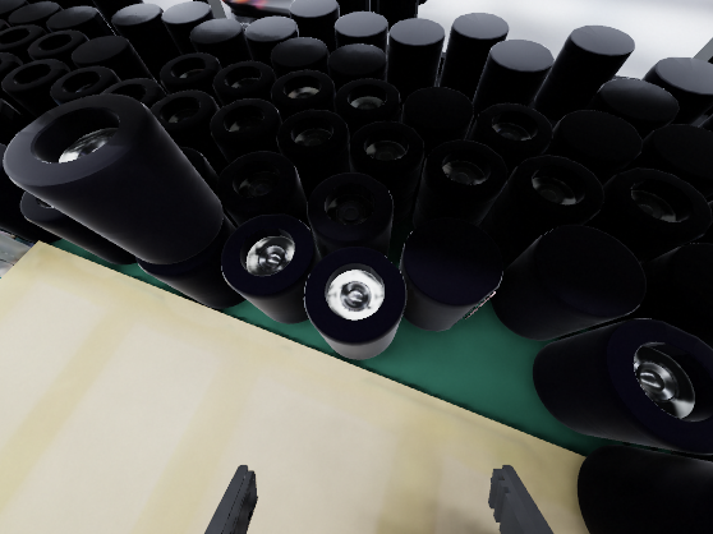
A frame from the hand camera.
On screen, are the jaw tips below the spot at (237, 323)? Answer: Yes.
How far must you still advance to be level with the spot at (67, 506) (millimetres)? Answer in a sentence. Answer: That'd be 96 mm.
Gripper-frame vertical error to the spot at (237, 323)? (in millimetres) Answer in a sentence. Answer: The up/down move of the end effector in its own frame that lines it up with the spot at (237, 323) is 39 mm down.
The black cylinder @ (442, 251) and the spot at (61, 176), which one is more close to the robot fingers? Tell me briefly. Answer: closer: the black cylinder @ (442, 251)
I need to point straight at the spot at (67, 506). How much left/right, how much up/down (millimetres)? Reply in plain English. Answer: 253 mm to the left and 157 mm down in the end effector's frame.
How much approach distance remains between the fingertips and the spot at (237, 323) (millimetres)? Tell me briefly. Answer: Close to 194 mm.
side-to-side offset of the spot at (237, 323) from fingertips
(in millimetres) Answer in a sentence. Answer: It comes to 140 mm to the left.
